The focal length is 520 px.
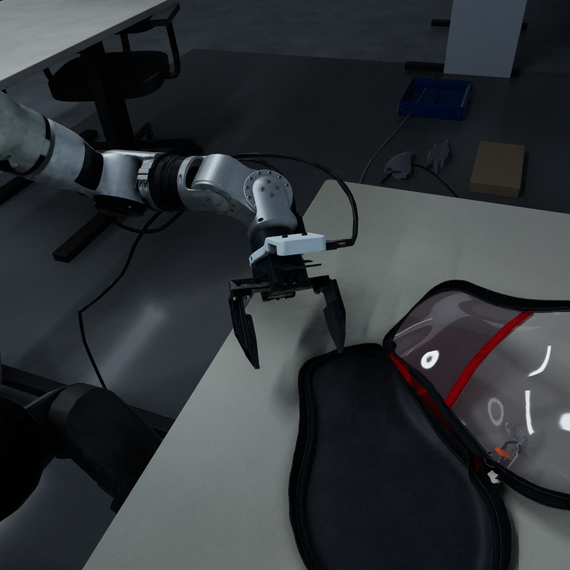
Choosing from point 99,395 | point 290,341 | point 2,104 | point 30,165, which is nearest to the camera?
point 2,104

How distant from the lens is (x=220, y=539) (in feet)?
1.47

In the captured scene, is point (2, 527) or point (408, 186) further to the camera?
point (408, 186)

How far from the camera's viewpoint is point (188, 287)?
189.3cm

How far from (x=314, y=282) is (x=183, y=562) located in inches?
11.68

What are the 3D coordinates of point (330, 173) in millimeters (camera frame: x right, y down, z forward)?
(49, -119, 563)

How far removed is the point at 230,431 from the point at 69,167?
12.51 inches

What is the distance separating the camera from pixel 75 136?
55.2 centimetres

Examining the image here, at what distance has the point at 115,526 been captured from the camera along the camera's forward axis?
461mm

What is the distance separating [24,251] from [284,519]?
6.555ft

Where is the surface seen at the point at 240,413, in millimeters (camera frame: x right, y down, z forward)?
(-46, 133, 543)

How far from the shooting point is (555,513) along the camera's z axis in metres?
0.45

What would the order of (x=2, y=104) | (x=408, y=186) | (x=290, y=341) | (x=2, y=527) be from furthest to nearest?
(x=408, y=186)
(x=2, y=527)
(x=290, y=341)
(x=2, y=104)

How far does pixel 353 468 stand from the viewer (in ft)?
1.59

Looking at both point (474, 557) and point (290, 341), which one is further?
point (290, 341)

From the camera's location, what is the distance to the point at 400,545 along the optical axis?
433mm

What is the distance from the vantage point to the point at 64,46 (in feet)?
5.76

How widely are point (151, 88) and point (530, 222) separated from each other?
1837 millimetres

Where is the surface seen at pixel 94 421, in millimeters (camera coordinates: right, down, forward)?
(-247, 176, 680)

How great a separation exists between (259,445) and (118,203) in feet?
1.03

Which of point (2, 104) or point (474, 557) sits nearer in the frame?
point (474, 557)

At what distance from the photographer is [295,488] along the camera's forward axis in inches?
18.59

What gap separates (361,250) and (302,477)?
35.6cm
